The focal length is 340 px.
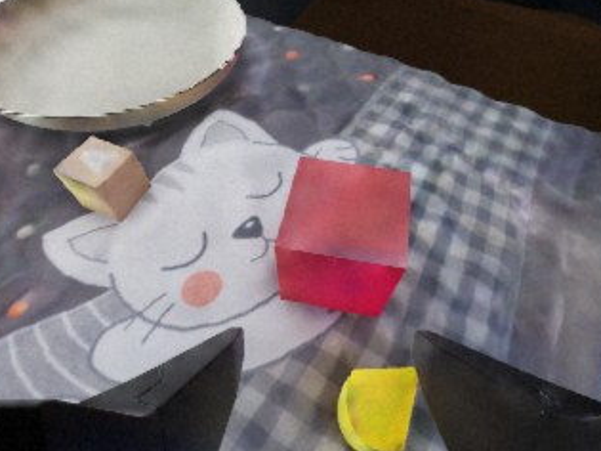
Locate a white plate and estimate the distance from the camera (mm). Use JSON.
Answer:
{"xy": [138, 33], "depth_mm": 313}

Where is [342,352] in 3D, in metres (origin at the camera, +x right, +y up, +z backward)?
(0.020, -0.061, -0.152)

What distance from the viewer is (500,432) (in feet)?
0.20

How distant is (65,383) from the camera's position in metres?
0.14

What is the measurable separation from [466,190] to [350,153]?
76 millimetres

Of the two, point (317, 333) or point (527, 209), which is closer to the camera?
point (317, 333)

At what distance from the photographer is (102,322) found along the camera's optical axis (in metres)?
0.16

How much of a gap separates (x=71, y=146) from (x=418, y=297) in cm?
23.5

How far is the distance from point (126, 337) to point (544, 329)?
0.653ft

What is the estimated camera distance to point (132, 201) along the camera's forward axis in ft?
0.65

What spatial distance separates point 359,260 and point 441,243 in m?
0.08

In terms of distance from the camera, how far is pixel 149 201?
201mm

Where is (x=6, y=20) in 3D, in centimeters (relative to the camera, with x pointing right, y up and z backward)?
(-22.6, 15.5, -29.2)

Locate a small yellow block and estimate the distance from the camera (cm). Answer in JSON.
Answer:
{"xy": [376, 417], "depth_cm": 10.9}

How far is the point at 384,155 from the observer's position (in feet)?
0.75

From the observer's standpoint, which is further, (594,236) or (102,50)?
(102,50)

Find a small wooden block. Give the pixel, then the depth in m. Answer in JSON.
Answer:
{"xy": [124, 180], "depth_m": 0.189}

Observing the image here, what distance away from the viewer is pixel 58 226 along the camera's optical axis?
0.643ft

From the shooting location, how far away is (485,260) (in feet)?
0.58

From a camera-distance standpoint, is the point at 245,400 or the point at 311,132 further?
the point at 311,132

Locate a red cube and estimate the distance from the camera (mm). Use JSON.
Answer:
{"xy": [346, 214], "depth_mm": 136}
